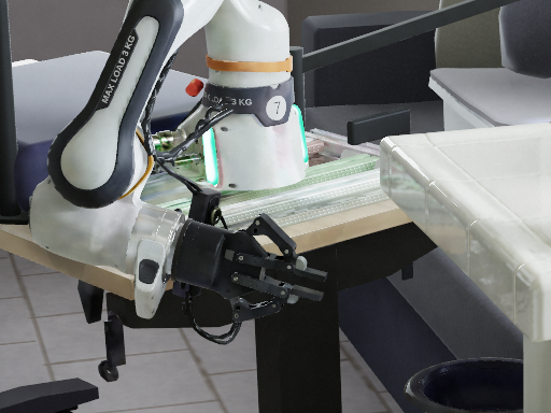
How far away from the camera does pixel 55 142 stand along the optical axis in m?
2.488

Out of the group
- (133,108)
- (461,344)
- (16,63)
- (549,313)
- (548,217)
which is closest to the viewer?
(549,313)

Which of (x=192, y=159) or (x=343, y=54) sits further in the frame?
(x=343, y=54)

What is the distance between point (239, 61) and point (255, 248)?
43.2 centimetres

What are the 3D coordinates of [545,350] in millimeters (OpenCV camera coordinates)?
(291, 155, 2371)

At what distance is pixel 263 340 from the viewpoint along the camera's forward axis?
2.997 metres

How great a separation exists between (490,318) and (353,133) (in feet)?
1.482

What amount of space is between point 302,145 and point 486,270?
34.58 inches

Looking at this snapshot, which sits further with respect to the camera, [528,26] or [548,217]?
[528,26]

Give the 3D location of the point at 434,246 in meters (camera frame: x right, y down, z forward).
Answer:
(0.225, 0.057, 3.121)

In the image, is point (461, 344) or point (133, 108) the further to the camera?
point (461, 344)

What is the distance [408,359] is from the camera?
4.193 meters

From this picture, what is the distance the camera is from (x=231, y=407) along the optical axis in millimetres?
4311

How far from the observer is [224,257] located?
2.573m

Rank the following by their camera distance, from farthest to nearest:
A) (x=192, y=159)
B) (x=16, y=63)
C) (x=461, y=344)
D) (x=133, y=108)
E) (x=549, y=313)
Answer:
(x=16, y=63) > (x=461, y=344) > (x=192, y=159) > (x=133, y=108) > (x=549, y=313)

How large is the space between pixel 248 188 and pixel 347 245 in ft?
0.546

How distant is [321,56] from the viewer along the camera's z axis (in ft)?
10.897

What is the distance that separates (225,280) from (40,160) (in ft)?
1.793

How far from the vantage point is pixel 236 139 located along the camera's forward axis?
9.683 feet

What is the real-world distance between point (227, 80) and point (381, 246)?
0.331 meters

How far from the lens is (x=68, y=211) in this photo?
2569 millimetres

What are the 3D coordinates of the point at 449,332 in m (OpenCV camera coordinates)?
(0.292, 0.212, 3.690)

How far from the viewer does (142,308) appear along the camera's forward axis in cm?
255.1
